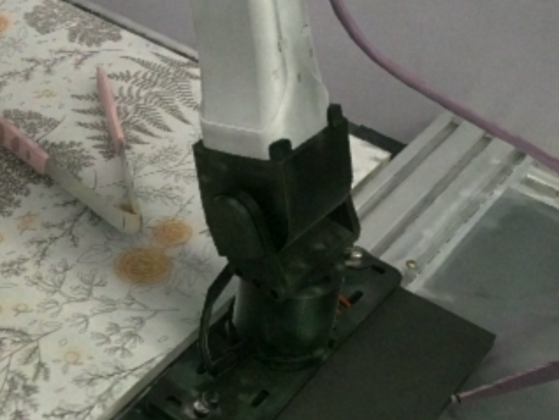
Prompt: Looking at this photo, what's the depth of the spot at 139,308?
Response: 79.7 cm

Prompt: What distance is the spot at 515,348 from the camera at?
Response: 80.4 cm

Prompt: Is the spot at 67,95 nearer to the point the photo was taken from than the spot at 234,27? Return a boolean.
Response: false

